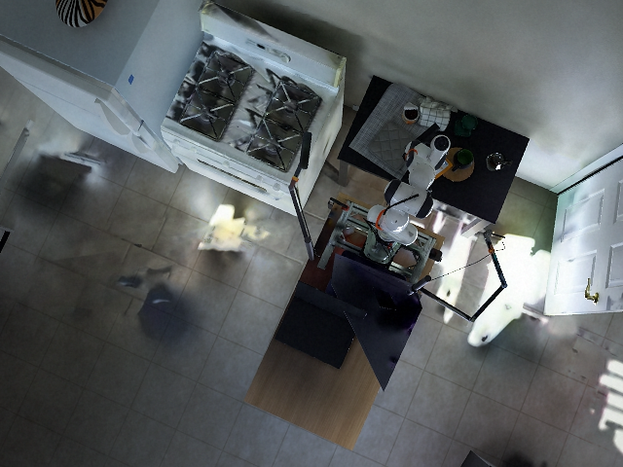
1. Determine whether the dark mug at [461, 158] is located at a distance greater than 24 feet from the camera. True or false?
False.
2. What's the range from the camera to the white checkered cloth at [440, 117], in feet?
About 12.6 feet.
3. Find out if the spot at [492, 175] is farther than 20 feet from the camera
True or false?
False.
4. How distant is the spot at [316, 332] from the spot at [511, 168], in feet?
About 4.4 feet.
